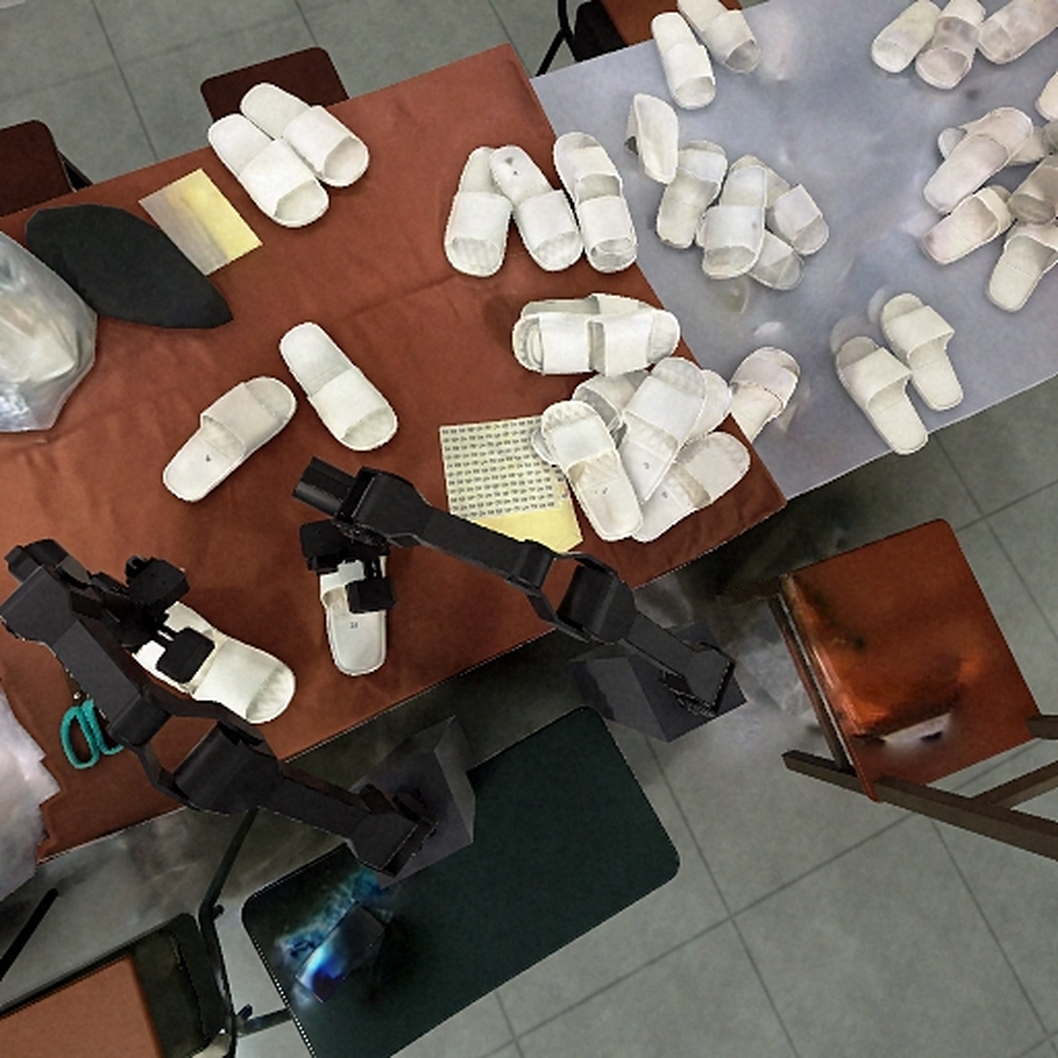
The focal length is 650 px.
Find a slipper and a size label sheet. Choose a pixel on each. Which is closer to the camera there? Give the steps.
Slipper: at (875, 395), depth ≈ 122.0 cm
Size label sheet: at (476, 488), depth ≈ 103.4 cm
Depths: 103.4 < 122.0
Answer: size label sheet
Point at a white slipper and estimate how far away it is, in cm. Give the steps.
Location: (209, 449)
Edges: (167, 485), (283, 384)
Apparent span = √((283 − 167)² + (485 − 384)²) = 154 px
Actual span ≈ 23.6 cm
Depth = focal length × actual span ÷ apparent span = 650 × 23.6 ÷ 154 = 99.6 cm
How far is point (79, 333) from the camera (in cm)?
101.8
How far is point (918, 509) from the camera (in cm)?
190.5
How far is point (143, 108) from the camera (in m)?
2.012
